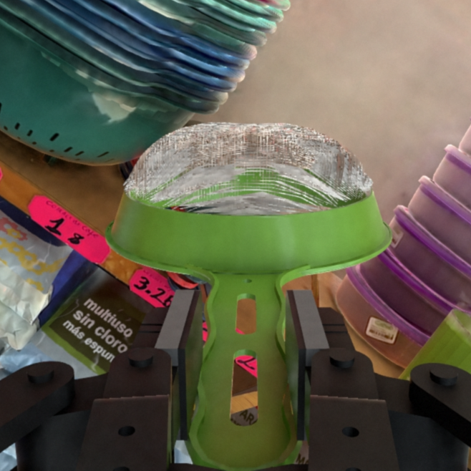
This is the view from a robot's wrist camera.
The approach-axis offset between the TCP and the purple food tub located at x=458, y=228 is 347 millimeters.
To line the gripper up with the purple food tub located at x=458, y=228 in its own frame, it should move 185 millimeters right and 67 millimeters down.
